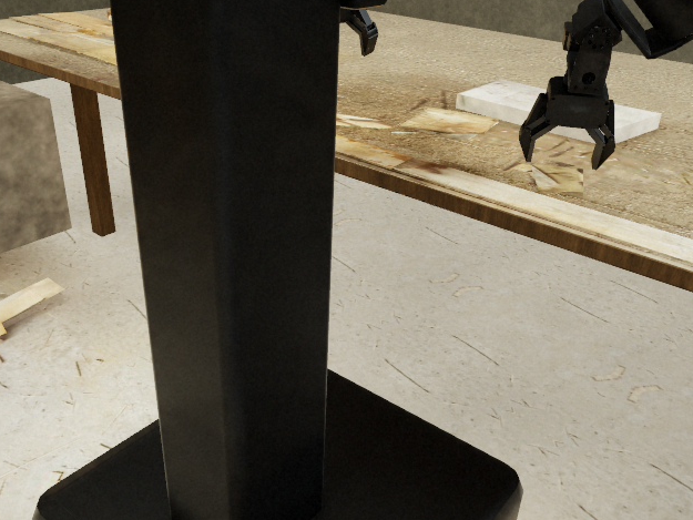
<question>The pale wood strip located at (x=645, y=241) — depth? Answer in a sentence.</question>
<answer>The depth of the pale wood strip located at (x=645, y=241) is 0.816 m.</answer>
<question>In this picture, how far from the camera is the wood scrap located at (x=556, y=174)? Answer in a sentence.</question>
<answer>The scene depth at the wood scrap located at (x=556, y=174) is 1.004 m.</answer>
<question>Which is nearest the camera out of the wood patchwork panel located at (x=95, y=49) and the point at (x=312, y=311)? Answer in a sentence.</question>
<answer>Of the point at (x=312, y=311) and the wood patchwork panel located at (x=95, y=49), the one nearer the lens is the point at (x=312, y=311).</answer>
